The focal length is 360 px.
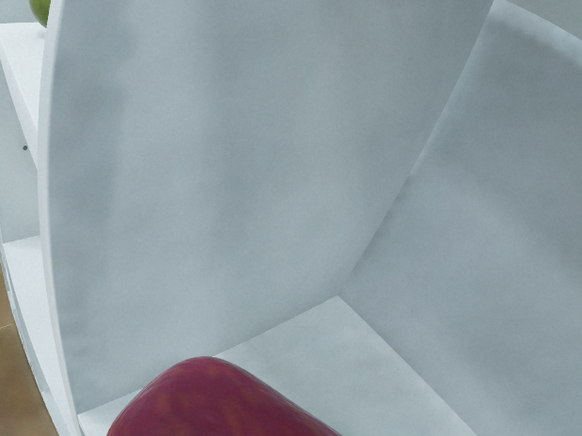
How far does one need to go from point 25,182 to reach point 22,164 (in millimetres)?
22

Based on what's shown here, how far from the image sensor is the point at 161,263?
10.5cm

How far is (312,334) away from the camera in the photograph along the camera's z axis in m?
0.21

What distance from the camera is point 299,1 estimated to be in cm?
8.1

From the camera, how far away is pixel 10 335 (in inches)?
23.92

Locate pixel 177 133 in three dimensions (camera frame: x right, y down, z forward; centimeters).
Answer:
(-2.7, -2.1, 8.2)

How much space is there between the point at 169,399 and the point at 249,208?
70mm

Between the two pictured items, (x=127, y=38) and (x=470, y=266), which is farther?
(x=470, y=266)

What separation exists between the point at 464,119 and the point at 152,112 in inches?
7.53

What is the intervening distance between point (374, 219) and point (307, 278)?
0.06 m

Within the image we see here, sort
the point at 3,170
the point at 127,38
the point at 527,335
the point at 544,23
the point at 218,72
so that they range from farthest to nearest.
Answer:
the point at 3,170 > the point at 527,335 > the point at 544,23 > the point at 218,72 > the point at 127,38

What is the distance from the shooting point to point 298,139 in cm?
11.6

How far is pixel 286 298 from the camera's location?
0.19m

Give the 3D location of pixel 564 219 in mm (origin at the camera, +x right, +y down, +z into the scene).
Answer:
(159, -5, 166)

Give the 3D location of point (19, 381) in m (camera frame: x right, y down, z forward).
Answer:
(-0.569, 0.331, 0.534)

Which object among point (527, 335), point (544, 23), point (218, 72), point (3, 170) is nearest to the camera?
point (218, 72)

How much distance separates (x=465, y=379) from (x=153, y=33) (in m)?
0.26

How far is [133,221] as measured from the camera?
87 millimetres

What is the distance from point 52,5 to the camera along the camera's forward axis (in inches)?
1.96

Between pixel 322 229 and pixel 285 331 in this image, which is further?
pixel 285 331

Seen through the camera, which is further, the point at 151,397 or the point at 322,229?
the point at 322,229

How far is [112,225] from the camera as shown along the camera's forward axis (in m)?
0.08

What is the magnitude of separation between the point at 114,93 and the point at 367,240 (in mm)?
190
